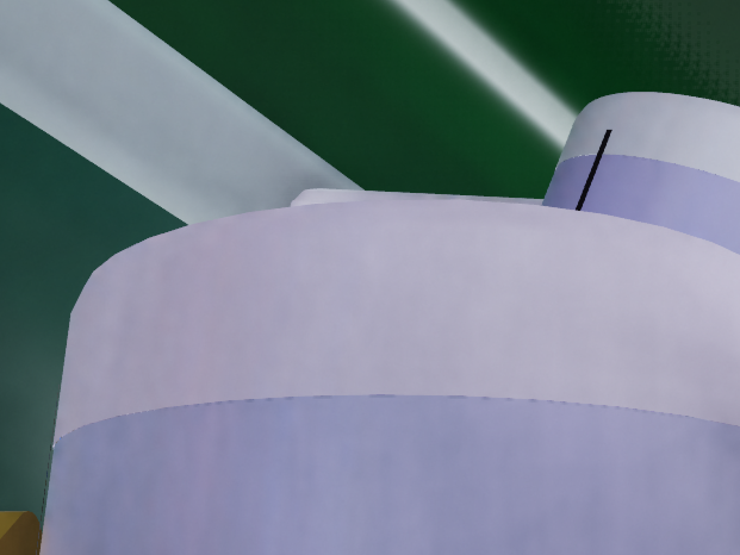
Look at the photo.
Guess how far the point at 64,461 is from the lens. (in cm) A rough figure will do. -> 8 cm.
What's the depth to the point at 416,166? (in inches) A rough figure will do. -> 14 in.
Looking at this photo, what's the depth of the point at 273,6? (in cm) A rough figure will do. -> 33 cm.
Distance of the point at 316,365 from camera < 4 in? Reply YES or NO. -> YES.
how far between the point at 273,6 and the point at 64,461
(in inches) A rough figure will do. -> 11 in.
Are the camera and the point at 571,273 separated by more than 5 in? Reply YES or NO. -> NO.
